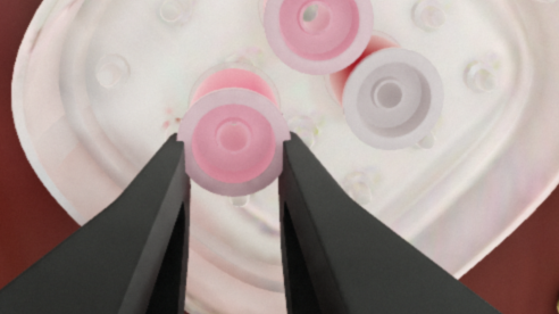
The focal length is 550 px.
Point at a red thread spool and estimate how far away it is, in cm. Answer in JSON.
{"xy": [395, 96], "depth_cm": 12.3}
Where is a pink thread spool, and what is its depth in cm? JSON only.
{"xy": [245, 104], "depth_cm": 10.6}
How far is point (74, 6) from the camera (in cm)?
12.2
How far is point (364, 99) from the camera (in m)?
0.120
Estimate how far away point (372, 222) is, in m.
0.074
